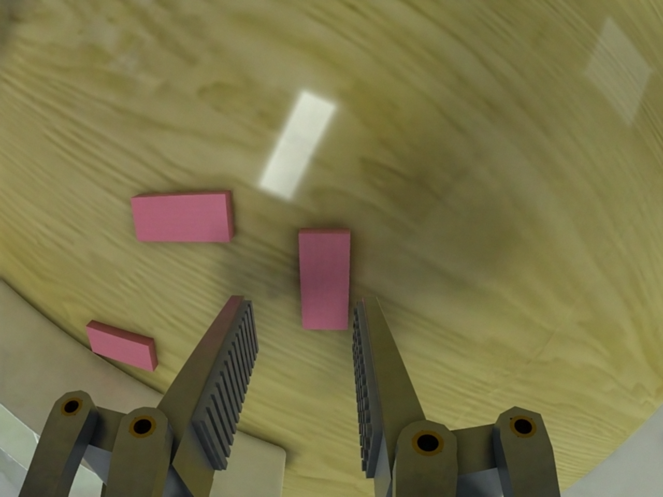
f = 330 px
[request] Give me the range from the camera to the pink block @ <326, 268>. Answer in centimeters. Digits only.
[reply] 13.1
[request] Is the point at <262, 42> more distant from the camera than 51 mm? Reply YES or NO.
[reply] YES.
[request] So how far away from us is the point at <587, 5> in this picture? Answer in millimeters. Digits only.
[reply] 89
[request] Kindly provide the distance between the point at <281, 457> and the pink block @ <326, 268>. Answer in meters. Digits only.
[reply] 0.140
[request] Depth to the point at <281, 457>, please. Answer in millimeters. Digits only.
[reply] 181
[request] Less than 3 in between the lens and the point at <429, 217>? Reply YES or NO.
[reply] NO.
